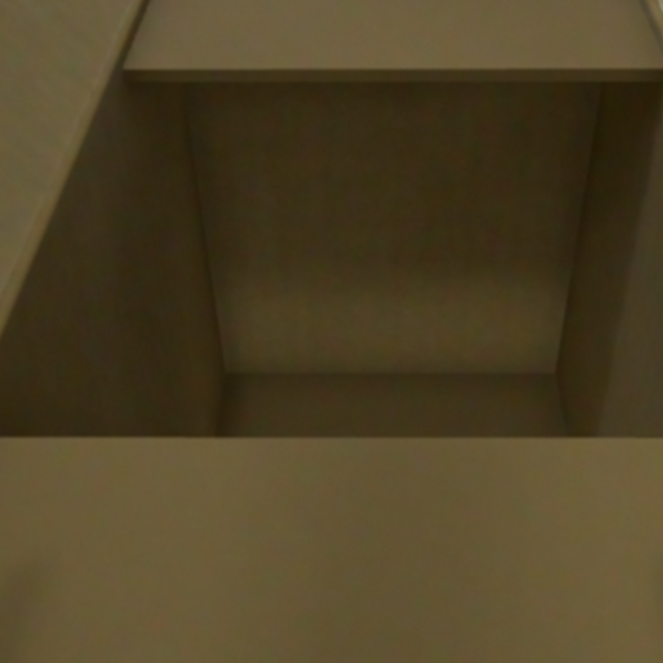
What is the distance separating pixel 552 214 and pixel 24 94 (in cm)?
14.7

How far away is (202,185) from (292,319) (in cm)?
4.9

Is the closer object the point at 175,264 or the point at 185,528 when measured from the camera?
the point at 185,528

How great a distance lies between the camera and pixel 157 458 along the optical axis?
11.3cm

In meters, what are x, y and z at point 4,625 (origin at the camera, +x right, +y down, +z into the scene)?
(-0.032, 0.028, 0.097)

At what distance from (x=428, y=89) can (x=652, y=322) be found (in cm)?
8.4

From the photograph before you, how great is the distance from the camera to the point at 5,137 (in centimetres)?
14.9

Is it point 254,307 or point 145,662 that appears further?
point 254,307

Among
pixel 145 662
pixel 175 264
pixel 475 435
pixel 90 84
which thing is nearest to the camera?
pixel 145 662

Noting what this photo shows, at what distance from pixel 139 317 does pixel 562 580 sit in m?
0.12

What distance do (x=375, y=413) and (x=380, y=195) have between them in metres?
0.07

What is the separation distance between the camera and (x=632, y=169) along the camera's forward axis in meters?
0.21

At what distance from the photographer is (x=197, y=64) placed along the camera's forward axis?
0.19 metres

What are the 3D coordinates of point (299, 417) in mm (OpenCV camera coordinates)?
(-9, 25, 287)

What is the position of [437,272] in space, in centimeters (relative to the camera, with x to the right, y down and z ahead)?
(2.9, -1.6, 27.4)

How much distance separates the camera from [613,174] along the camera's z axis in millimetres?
223

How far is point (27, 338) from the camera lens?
13.5 cm

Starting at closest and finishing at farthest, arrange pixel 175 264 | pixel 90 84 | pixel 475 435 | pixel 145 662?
pixel 145 662 → pixel 90 84 → pixel 175 264 → pixel 475 435

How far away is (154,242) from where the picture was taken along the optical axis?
209 mm

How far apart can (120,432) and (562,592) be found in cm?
10.4

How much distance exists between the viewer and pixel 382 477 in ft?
0.36

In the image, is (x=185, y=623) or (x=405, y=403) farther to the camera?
(x=405, y=403)

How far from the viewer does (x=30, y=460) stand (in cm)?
11.3
